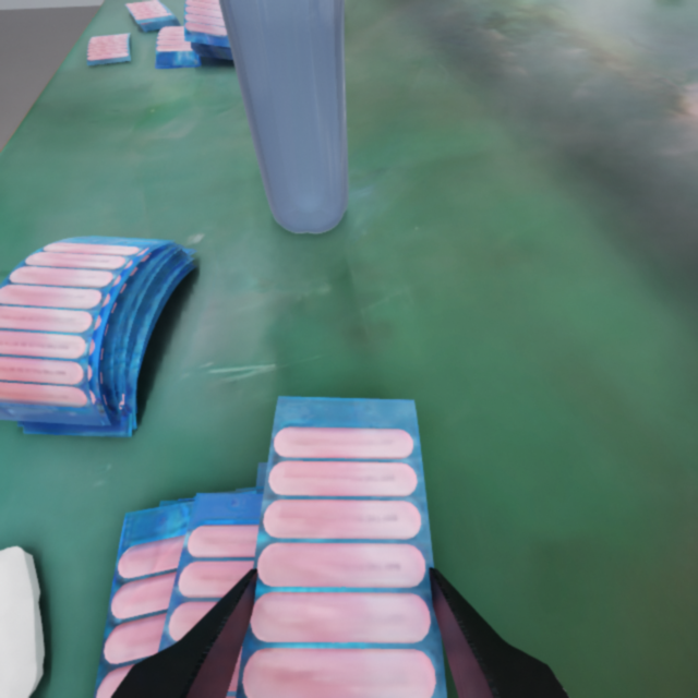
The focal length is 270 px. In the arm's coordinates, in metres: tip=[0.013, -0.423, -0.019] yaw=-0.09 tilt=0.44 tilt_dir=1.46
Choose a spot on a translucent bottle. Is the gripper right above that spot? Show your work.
Translucent bottle: at (267, 45)
Going straight down, the gripper lands at: (344, 550)
Offset right in the image ≈ -0.037 m
Offset up in the image ≈ 0.199 m
Image right, in the arm's axes = (cos(yaw), sin(yaw)) = (cos(-0.09), sin(-0.09)) = (0.996, -0.090)
Image up, in the arm's axes = (-sin(yaw), cos(yaw)) = (0.090, 0.996)
Move = offset right × image right + offset up × image up = -0.037 × (0.996, -0.090) + 0.199 × (0.090, 0.996) = (-0.019, 0.202) m
Target = tip + move = (0.013, -0.423) + (-0.019, 0.202) = (-0.006, -0.221) m
Length of the move = √((-0.019)² + 0.202²) = 0.203 m
Lined up (within 0.02 m)? 0.203 ≥ 0.02, so no
